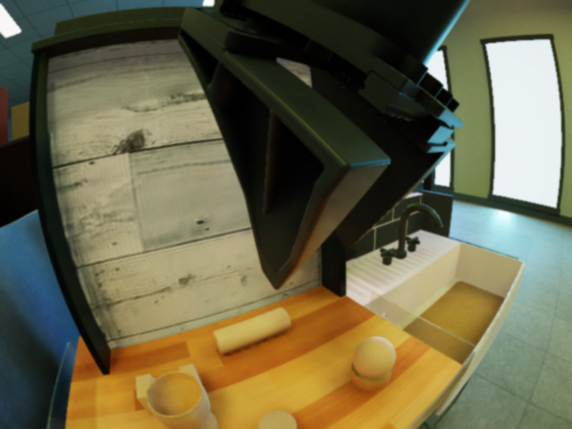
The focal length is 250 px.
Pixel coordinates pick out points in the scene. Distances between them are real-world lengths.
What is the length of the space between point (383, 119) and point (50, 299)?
518 mm

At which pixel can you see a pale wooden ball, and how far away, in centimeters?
(374, 358), 18.3 centimeters

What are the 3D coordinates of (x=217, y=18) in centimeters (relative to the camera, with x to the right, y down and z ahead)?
(-2.5, -7.2, 7.0)

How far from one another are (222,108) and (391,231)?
496 millimetres

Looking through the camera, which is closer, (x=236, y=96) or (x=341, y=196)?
(x=341, y=196)

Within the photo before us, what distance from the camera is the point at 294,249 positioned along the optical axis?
0.079 m

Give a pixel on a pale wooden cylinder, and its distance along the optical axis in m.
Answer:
[264, 330], 0.265 m

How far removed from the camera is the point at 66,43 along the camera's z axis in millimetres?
135

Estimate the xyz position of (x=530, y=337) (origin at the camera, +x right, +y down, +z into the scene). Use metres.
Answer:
(1.063, 0.534, 0.629)

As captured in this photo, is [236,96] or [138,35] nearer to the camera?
[236,96]

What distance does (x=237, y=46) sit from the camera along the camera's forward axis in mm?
62

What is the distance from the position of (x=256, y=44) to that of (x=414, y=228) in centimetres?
59.4

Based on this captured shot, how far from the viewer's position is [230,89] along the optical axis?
8.0 centimetres

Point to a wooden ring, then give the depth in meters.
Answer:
(371, 386), 0.186 meters

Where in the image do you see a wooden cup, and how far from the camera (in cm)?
(177,407), 14.5 cm

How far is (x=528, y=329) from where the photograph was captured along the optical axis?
2.211 feet

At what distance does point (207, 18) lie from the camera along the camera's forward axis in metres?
0.064

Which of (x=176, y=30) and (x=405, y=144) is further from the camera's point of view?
(x=176, y=30)

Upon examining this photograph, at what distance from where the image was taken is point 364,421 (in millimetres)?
157

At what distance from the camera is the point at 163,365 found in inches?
8.92

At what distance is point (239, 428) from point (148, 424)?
0.283ft
